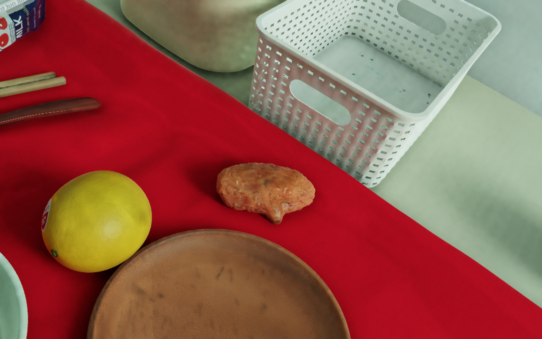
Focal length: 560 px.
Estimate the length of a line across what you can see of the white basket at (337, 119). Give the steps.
Actual size ≈ 15.3 cm
Opposite edges: (282, 2), (441, 109)
Size in the image = sqrt((441 - 282)^2 + (109 - 2)^2) = 192 px
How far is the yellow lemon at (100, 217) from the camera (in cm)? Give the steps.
Actual size ≈ 6.2 cm
Opposite edges: (49, 252), (142, 190)
Size in the image = sqrt((142 - 49)^2 + (252 - 190)^2) = 112 px
Depth = focal length * actual size / size in the image = 560 * 6.2 / 112 = 31.0 cm
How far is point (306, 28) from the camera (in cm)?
50.3
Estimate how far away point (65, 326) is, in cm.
30.7
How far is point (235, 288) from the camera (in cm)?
34.8
